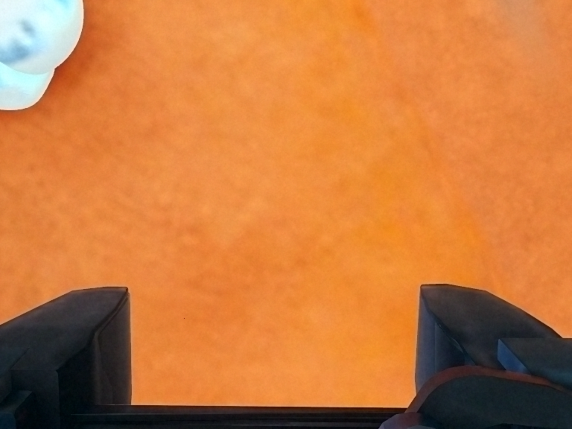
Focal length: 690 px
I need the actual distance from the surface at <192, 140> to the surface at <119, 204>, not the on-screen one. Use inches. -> 1.2 inches
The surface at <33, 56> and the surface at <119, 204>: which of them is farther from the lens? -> the surface at <119, 204>
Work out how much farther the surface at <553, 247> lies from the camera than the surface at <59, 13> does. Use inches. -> 1.3 inches
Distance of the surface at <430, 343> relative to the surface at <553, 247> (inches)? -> 4.7 inches
